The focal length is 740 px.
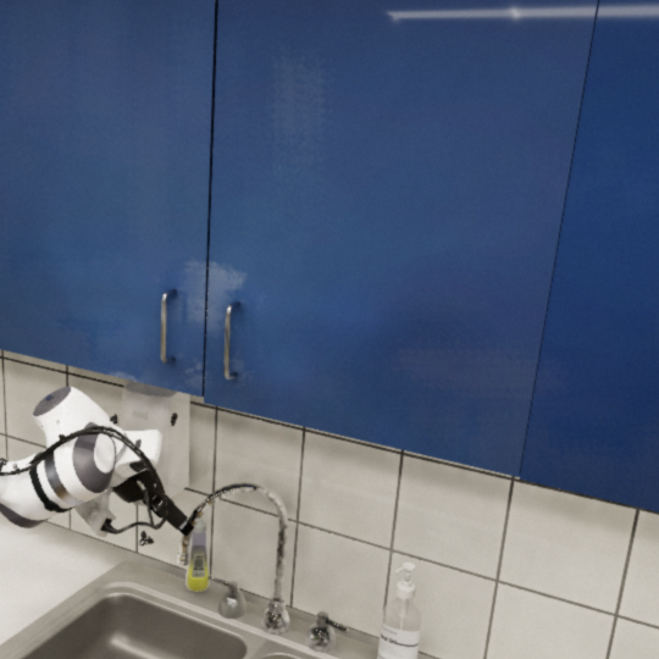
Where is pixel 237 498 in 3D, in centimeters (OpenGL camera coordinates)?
(-19.5, -35.8, -154.5)

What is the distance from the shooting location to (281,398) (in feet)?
3.355

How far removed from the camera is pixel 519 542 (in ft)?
4.308

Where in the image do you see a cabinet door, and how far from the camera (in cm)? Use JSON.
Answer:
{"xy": [127, 289], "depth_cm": 109.9}

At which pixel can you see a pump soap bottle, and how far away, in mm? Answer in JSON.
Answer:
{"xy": [405, 626], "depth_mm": 1329}

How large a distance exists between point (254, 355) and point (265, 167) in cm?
25.4

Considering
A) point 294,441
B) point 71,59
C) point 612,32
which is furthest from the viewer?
point 294,441

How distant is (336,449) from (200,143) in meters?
0.670

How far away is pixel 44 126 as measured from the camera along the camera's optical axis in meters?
1.106

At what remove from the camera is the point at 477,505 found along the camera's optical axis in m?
1.332

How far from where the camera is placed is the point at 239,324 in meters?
1.028

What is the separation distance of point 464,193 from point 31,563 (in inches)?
51.28

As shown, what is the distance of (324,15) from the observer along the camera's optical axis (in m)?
0.904

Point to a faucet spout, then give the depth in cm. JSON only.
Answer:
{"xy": [283, 536], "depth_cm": 141.3}

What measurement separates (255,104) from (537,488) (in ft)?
2.598

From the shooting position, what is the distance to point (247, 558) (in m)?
1.563

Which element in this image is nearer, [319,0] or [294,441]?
[319,0]

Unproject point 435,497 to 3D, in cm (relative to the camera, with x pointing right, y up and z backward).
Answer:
(19.4, -31.0, -136.3)

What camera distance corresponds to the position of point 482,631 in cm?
137.1

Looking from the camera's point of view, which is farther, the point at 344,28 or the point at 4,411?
the point at 4,411
